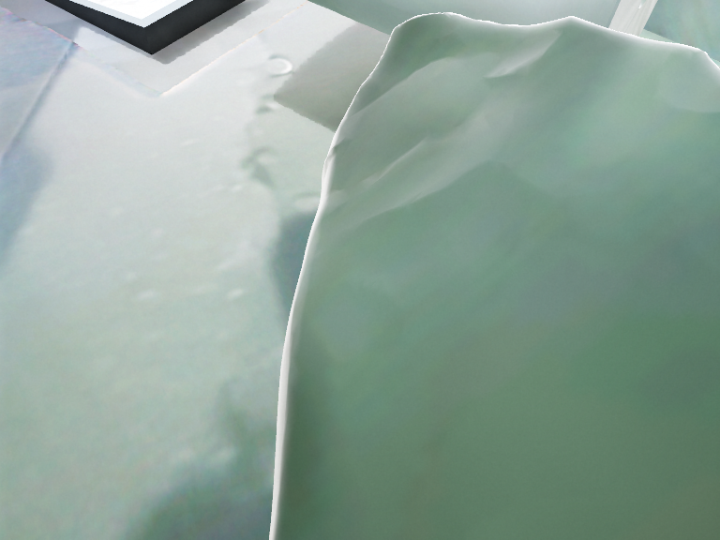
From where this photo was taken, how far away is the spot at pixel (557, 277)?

about 135 millimetres

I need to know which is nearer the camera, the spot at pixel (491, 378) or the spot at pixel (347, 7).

the spot at pixel (491, 378)

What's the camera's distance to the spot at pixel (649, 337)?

about 121 millimetres

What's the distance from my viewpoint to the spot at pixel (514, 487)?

about 112 millimetres

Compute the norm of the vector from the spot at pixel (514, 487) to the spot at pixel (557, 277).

about 52 millimetres

